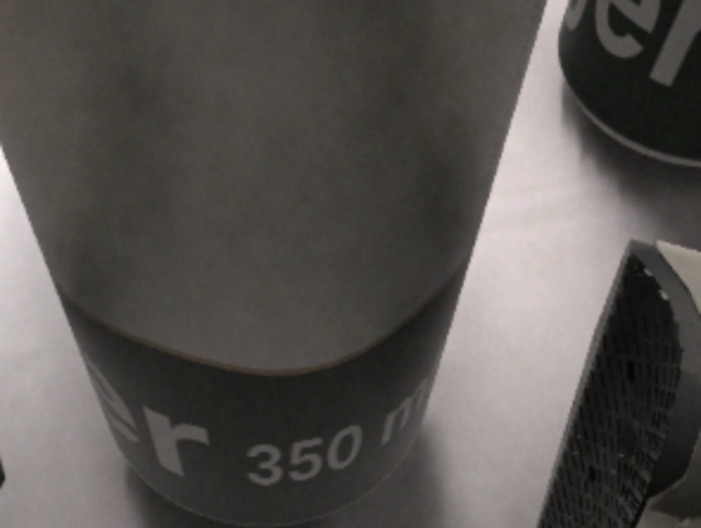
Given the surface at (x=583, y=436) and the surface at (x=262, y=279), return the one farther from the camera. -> surface at (x=583, y=436)
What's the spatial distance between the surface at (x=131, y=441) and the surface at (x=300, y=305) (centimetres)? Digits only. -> 5.5
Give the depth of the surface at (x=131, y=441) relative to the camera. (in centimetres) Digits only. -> 13.3
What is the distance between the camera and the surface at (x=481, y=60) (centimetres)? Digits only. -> 7.5
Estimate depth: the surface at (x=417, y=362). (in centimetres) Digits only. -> 11.9
